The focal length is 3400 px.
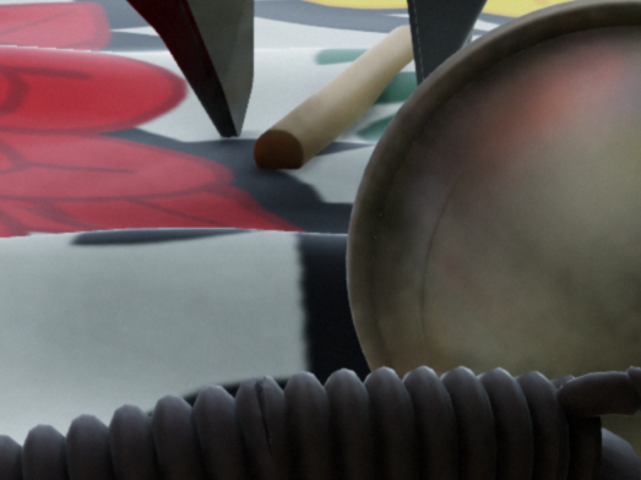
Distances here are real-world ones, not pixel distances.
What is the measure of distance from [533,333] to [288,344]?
0.095 metres

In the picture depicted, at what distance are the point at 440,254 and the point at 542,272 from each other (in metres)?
0.017

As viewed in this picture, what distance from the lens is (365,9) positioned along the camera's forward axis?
0.643 meters

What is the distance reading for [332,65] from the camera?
57.2cm

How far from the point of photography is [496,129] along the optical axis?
0.320 meters

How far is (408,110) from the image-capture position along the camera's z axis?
32.5 cm

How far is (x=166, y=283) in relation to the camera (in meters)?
0.402

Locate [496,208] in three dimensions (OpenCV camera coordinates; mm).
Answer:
(16, -3, 314)

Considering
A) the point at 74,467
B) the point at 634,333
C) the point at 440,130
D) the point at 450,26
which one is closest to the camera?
the point at 74,467

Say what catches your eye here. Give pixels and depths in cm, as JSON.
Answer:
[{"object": "wooden stick", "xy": [303, 143], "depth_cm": 51.0}]

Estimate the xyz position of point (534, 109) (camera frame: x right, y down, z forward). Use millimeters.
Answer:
(20, -12, 319)

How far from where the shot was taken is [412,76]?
567mm

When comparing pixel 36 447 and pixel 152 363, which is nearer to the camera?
pixel 36 447

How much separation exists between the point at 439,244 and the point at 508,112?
14mm

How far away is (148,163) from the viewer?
1.689 feet

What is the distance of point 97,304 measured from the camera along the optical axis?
0.399 m

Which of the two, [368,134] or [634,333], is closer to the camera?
[634,333]

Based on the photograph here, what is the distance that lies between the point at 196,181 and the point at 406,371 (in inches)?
6.84
